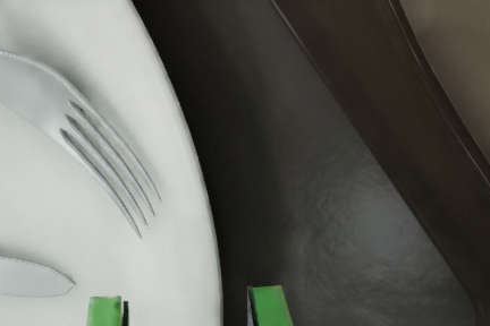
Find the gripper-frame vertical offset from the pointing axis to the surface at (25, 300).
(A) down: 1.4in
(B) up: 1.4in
A

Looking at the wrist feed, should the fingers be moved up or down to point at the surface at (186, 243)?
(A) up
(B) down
A

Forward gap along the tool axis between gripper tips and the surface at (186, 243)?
0.4in

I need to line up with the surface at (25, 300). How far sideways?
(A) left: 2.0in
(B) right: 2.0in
A

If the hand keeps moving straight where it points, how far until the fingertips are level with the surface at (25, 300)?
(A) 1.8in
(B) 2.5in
B

